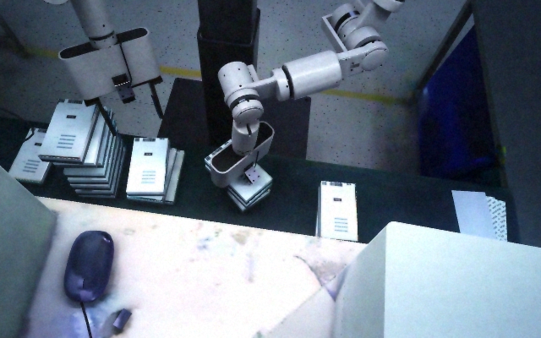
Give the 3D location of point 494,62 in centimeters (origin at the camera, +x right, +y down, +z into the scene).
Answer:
(78.2, -37.0, 136.0)

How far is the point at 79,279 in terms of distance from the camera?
483 millimetres

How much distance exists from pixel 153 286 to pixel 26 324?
0.153 m

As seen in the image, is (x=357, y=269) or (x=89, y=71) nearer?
(x=357, y=269)

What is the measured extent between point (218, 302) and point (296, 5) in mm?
2134

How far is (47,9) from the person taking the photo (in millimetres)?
2137

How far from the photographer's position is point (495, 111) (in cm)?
125.8

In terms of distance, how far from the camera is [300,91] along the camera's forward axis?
28.38 inches

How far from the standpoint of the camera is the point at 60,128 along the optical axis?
2.817 ft

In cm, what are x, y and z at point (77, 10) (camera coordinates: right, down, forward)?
(-32.0, -26.3, 64.7)

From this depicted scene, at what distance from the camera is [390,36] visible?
223.3cm

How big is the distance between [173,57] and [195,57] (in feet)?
0.372

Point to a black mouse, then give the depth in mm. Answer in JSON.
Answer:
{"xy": [92, 263], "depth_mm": 492}

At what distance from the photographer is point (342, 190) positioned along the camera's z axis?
974 mm

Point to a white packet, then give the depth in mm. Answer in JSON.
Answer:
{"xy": [76, 126], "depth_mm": 864}

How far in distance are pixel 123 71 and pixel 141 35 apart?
0.245 feet

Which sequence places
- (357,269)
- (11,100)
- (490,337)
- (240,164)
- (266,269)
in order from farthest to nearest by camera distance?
1. (11,100)
2. (240,164)
3. (266,269)
4. (357,269)
5. (490,337)

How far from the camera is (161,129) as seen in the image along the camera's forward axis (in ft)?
4.895

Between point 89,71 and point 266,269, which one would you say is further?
point 89,71
